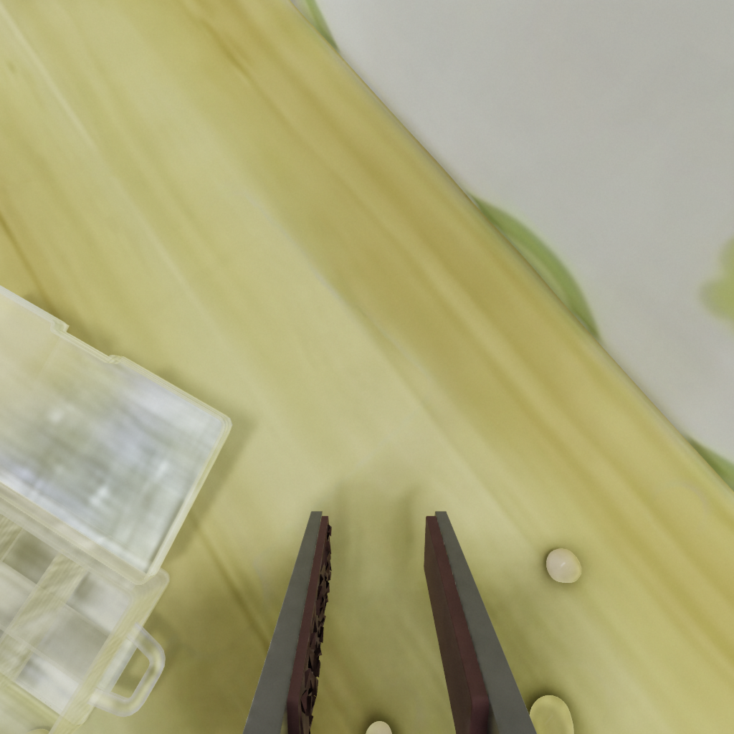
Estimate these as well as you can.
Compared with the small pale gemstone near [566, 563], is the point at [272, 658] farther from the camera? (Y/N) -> N
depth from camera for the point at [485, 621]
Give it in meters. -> 0.081 meters
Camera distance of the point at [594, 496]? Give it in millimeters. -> 175 millimeters
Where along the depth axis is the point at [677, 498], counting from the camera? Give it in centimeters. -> 17.4 centimeters
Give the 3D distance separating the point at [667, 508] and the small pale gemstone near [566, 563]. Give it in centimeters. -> 5.6 centimeters
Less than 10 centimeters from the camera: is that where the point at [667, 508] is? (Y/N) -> N
